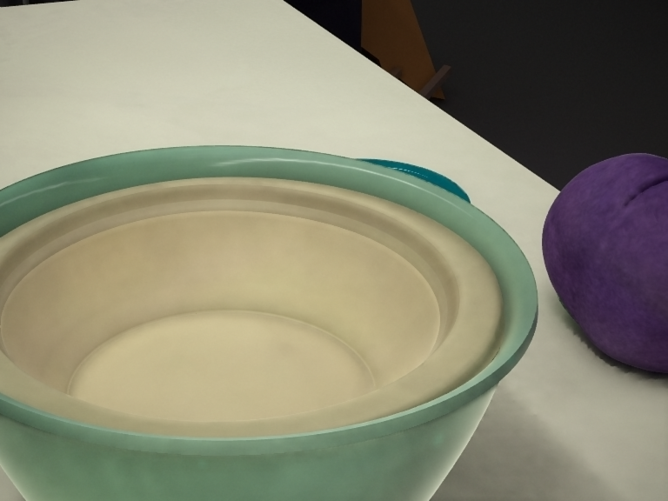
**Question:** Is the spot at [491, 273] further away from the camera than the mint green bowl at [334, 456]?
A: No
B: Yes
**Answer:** B

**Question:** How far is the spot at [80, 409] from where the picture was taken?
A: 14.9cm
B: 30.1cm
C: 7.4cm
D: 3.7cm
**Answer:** B

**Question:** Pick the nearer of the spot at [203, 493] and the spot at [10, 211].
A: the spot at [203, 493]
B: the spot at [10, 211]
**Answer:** A

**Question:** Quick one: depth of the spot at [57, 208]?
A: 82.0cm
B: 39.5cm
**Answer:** B

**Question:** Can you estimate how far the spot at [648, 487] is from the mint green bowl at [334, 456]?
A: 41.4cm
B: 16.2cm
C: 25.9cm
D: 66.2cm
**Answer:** B

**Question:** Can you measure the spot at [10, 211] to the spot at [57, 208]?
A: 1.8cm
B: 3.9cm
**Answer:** A

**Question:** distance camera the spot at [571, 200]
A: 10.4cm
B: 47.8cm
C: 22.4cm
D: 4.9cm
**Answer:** B

